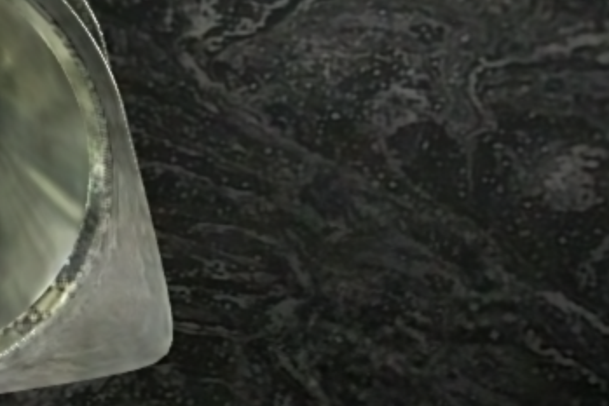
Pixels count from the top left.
1. Does reaching the spot at x=86, y=142 mean moving the hand left or right?
left
2. Move the end effector until it points at the spot at x=63, y=385 — how far in each direction, sideways and vertical? (in cm)
5.3 centimetres to the left and 20.1 centimetres down
3. Forward gap along the gripper's pointing direction between gripper tips and the spot at x=63, y=385? (in cm)
22.3 centimetres
4. tcp to the spot at x=86, y=142 along the approach axis, how far
(in cm)
8.3 centimetres
